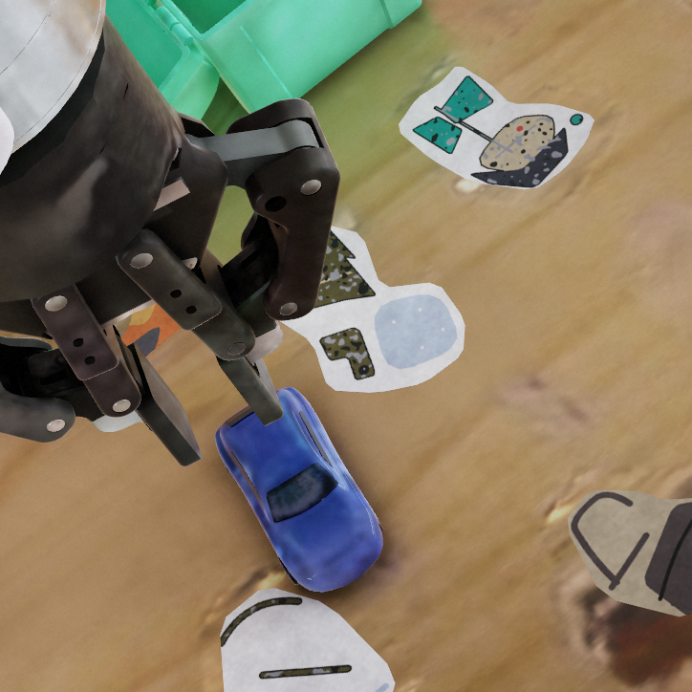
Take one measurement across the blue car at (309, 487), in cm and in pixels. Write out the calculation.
Actual span ≈ 3.1 cm
Endpoints: (257, 518), (344, 467)
Span in the image = √((344 - 257)² + (518 - 467)²) = 101 px
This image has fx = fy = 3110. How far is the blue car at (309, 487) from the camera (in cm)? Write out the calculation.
Distance = focal length × actual span / span in the image = 3110 × 3.1 / 101 = 95.5 cm
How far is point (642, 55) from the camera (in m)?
1.00
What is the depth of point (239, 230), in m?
1.03
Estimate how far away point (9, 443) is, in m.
1.02
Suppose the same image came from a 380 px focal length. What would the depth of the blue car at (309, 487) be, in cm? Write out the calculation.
Distance = focal length × actual span / span in the image = 380 × 3.1 / 101 = 11.7 cm
